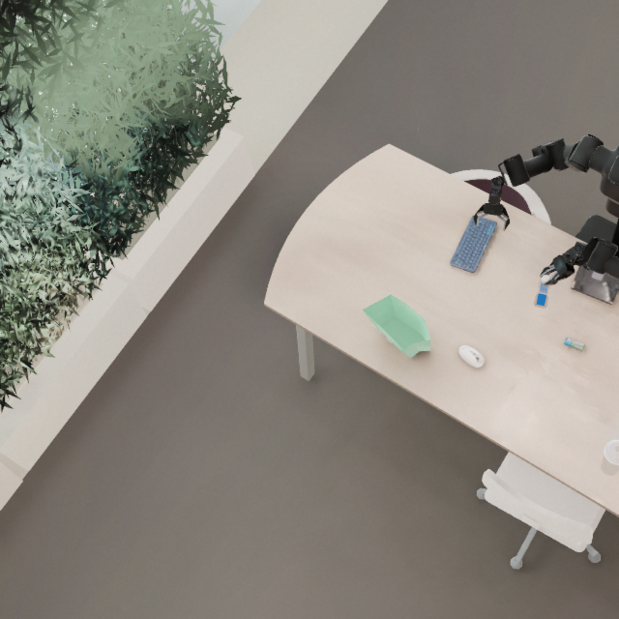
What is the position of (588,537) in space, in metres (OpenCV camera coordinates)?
(1.061, 0.866, 3.806)

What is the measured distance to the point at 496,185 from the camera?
163.47 inches

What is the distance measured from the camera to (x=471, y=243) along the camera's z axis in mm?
4423

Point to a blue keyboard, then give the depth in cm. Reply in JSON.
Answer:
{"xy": [477, 245], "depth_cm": 441.4}

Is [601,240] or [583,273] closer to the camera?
[601,240]

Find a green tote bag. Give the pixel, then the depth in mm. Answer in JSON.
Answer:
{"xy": [397, 318], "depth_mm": 4310}

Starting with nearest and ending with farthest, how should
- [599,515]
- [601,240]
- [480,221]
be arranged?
[601,240] → [599,515] → [480,221]

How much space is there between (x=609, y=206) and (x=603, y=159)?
0.908ft

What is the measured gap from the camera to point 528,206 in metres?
4.55

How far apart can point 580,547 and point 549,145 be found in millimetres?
1686

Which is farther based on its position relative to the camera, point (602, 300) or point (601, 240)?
point (602, 300)

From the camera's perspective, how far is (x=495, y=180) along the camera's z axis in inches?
163.39

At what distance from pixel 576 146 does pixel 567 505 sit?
1.48m

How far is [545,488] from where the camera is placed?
13.776 ft

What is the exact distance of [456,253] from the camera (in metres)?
4.41

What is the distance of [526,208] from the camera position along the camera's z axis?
14.995 ft

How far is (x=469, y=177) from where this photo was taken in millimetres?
4659

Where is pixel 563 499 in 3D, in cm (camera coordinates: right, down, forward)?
(105.8, 79.2, 417.0)

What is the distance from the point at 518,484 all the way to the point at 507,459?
0.386 feet
